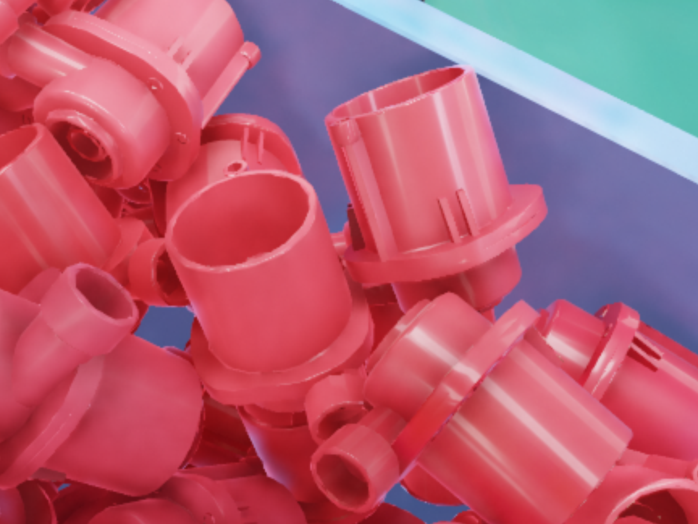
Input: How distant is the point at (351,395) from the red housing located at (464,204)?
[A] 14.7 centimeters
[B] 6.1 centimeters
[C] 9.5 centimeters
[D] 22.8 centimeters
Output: [B]
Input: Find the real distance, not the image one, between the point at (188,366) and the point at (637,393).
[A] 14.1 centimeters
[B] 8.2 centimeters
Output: [A]
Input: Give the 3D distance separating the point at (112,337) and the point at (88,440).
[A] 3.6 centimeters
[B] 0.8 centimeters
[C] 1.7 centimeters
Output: [A]
